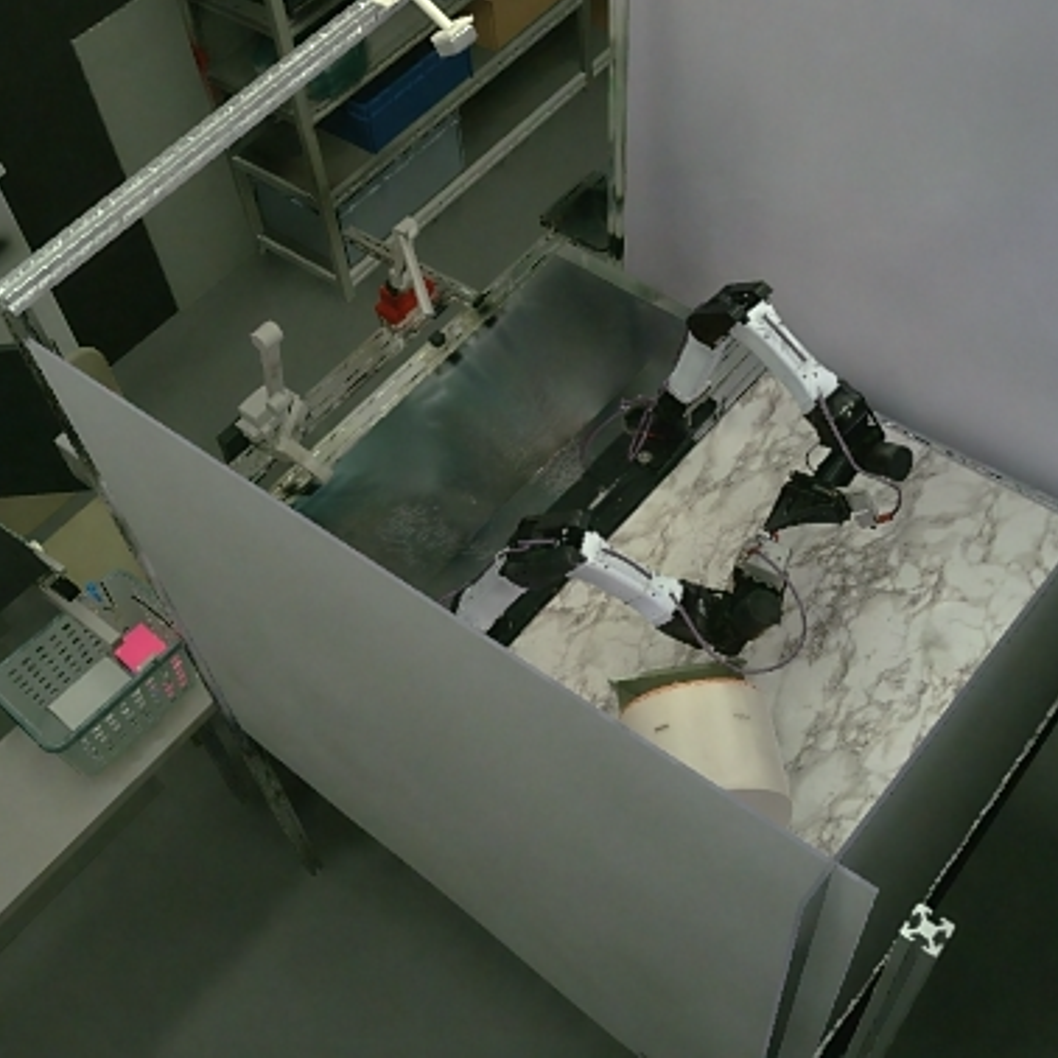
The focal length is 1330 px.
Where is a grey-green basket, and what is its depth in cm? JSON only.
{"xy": [37, 717], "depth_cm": 228.2}
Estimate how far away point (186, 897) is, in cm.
289.7
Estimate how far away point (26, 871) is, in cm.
213.7
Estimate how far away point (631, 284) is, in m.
2.760
